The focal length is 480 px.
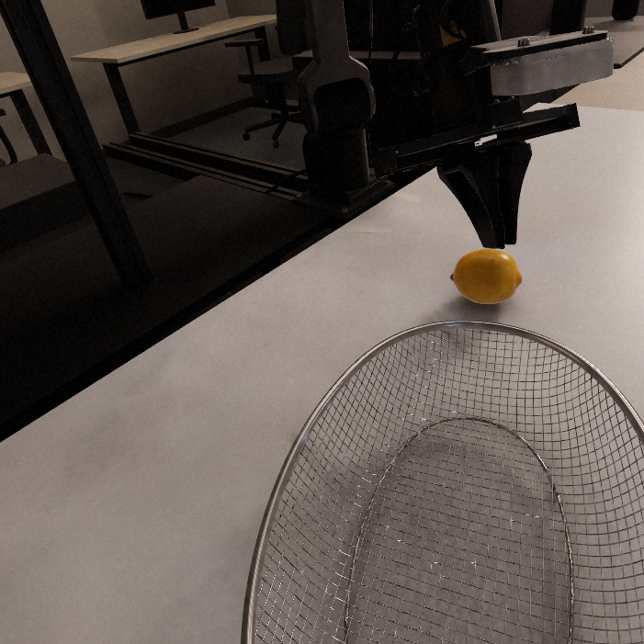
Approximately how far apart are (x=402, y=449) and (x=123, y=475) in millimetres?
227

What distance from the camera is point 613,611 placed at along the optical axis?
291 millimetres

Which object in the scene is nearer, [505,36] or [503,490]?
[503,490]

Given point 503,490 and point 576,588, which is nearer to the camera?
point 576,588

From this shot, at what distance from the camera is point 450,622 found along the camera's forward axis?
30.0 centimetres

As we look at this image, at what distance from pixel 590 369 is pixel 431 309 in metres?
0.198

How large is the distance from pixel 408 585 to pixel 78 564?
22.7 centimetres

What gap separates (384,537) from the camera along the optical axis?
332 mm

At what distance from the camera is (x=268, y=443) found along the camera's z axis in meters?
0.414

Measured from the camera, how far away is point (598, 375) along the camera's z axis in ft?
1.075

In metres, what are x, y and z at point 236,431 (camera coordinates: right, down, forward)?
(-0.073, 0.091, 0.428)

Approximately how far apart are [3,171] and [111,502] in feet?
2.820

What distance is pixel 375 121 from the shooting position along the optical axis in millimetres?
1845

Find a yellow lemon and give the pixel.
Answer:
(479, 284)

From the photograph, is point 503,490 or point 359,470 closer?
point 503,490

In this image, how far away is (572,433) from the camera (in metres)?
0.378

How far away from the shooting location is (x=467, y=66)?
11.67 inches

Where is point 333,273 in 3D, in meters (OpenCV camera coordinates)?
(0.014, -0.062, 0.592)
